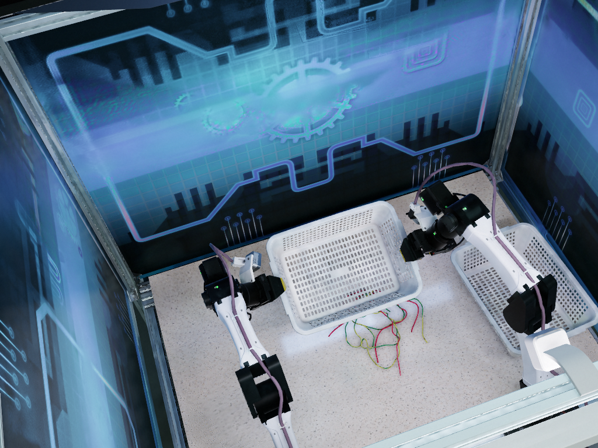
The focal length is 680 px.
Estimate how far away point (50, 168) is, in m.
1.550
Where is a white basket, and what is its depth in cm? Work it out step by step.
Position in the image: (277, 249)
Opposite edges: (327, 216), (361, 317)
Size in pixels = sqrt((361 - 327)**2 + (317 - 216)**2) = 107 px
Real size ~ 26.8 cm
Depth = focal length * real size / size in pixels = 680 * 26.8 / 107 = 170.3 cm
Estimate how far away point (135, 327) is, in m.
2.024
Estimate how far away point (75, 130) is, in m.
1.562
